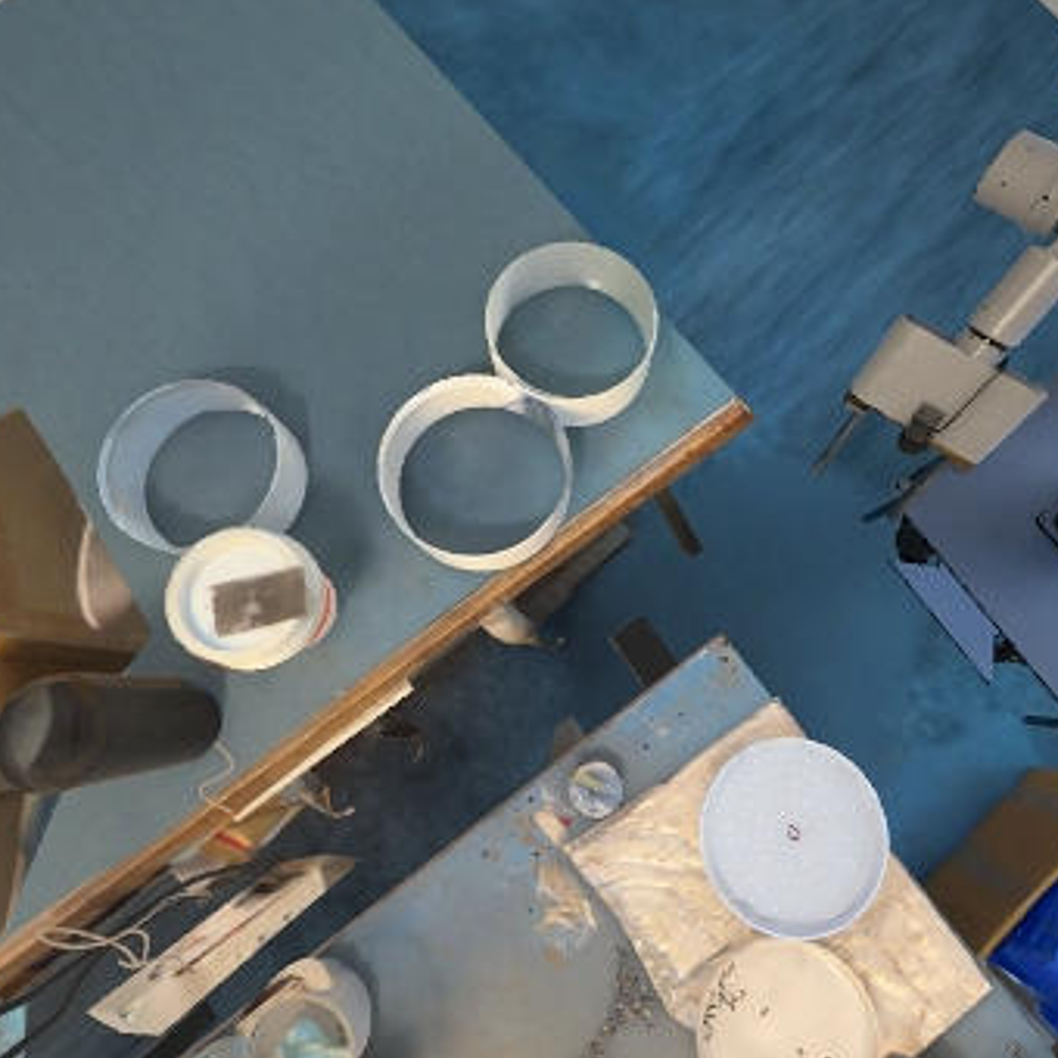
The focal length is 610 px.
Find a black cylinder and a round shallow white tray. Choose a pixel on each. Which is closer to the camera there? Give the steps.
Black cylinder: pixel (70, 726), depth ≈ 47.2 cm
Round shallow white tray: pixel (801, 875), depth ≈ 57.0 cm
Comparison: 47.2 < 57.0
Answer: black cylinder
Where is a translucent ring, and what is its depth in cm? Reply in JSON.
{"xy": [113, 480], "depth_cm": 60.0}
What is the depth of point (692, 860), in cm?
58.6
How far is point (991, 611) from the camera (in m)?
1.150
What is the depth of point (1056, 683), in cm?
112.9
